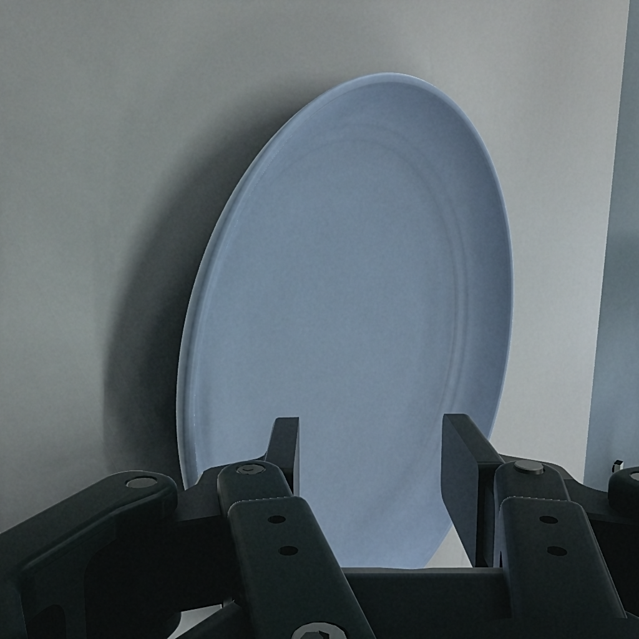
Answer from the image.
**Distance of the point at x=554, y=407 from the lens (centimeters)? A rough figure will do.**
47cm

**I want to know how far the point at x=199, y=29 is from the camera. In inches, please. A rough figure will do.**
8in

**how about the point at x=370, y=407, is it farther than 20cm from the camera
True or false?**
true

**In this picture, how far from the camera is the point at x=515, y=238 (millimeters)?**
379mm

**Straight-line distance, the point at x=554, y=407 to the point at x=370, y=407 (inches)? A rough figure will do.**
9in

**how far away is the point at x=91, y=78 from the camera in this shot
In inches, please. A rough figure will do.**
7in

